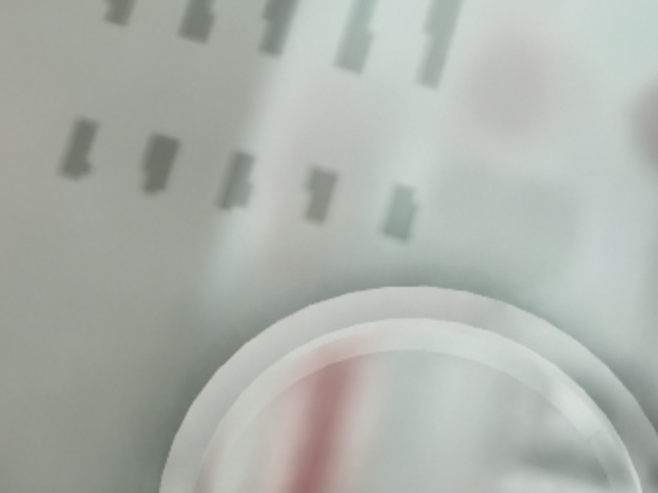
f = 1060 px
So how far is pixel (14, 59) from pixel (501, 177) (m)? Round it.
0.08 m
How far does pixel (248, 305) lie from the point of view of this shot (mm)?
160 mm
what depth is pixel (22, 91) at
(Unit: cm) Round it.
17 cm
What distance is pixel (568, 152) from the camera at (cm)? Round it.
16 cm
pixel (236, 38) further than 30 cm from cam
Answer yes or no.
No
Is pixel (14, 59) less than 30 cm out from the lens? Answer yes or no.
Yes
